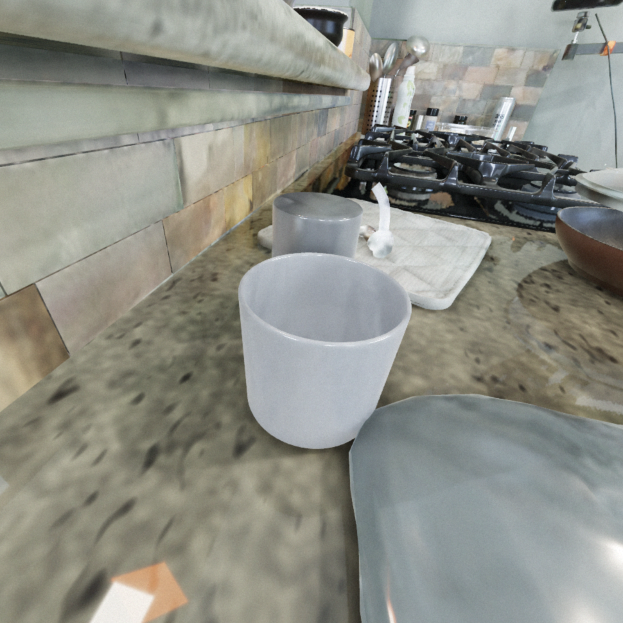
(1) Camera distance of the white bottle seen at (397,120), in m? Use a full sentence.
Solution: Along the camera's viewing axis, the white bottle seen at (397,120) is 1.089m out.
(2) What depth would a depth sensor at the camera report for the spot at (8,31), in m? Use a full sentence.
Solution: Looking through the camera, the spot at (8,31) is about 0.069m away.
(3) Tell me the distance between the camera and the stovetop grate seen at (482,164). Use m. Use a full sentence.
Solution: In this image, the depth of the stovetop grate seen at (482,164) is roughly 0.522m.
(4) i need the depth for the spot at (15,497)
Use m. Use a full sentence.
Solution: Measured from the camera, the spot at (15,497) is 0.111m away.
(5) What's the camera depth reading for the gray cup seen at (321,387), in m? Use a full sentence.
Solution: The distance between the lens and the gray cup seen at (321,387) is 0.114m.
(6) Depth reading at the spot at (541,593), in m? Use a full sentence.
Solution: Along the camera's viewing axis, the spot at (541,593) is 0.085m out.
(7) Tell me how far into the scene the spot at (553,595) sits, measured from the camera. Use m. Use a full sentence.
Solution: Looking through the camera, the spot at (553,595) is about 0.086m away.
